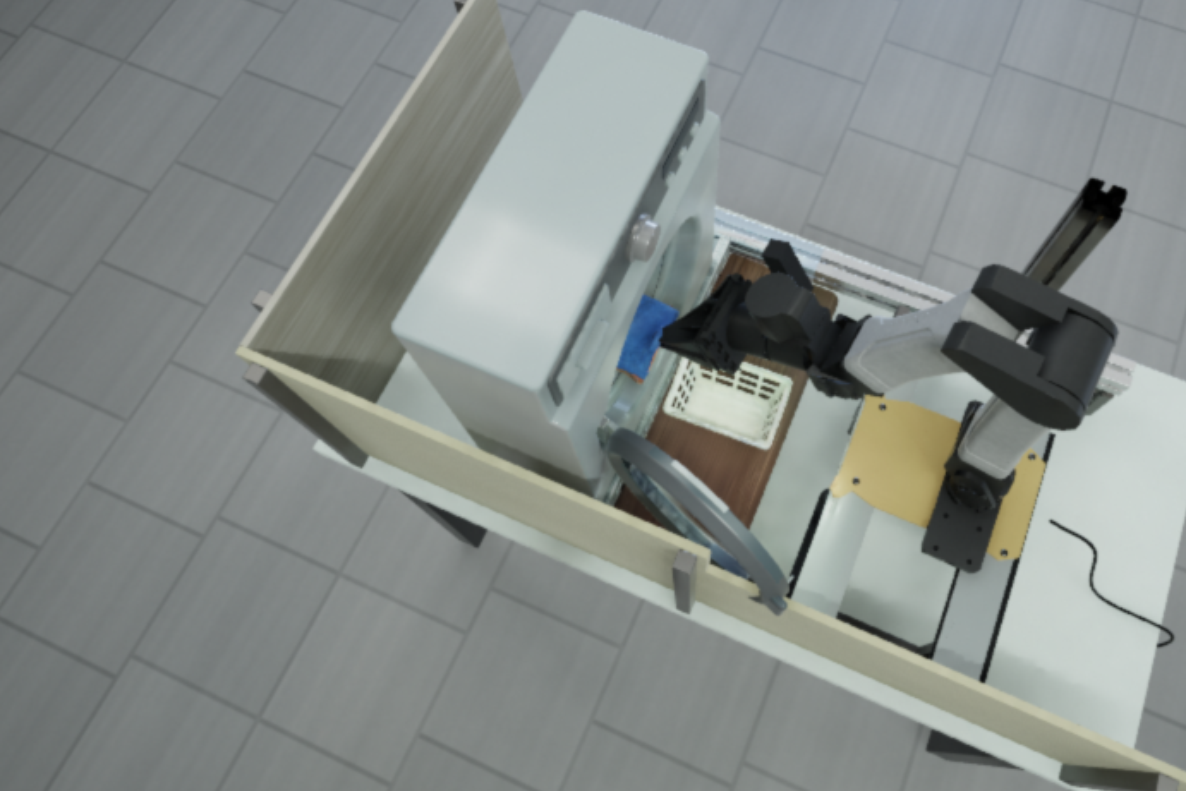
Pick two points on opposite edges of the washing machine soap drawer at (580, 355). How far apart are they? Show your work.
True span ≈ 10.1 cm
Edges: (561, 395), (609, 298)
Span in pixels = √((609 − 561)² + (395 − 298)²) = 108 px
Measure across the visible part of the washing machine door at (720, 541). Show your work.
True span ≈ 25.6 cm
Edges: (607, 428), (786, 607)
Span in pixels = √((786 − 607)² + (607 − 428)²) = 253 px
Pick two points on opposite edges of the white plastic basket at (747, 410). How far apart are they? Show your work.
True span ≈ 14.7 cm
Edges: (674, 376), (782, 416)
Span in pixels = √((782 − 674)² + (416 − 376)²) = 115 px
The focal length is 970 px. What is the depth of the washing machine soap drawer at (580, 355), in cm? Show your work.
Depth = focal length × true span ÷ span in pixels = 970 × 10.1 ÷ 108 = 90.7 cm
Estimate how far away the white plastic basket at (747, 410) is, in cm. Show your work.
Depth = focal length × true span ÷ span in pixels = 970 × 14.7 ÷ 115 = 124.0 cm
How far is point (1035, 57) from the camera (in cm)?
260.6
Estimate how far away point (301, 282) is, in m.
1.083
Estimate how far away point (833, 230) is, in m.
2.390
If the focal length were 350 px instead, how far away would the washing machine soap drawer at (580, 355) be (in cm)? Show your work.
Depth = focal length × true span ÷ span in pixels = 350 × 10.1 ÷ 108 = 32.7 cm
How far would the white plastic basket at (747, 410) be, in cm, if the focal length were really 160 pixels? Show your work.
Depth = focal length × true span ÷ span in pixels = 160 × 14.7 ÷ 115 = 20.5 cm
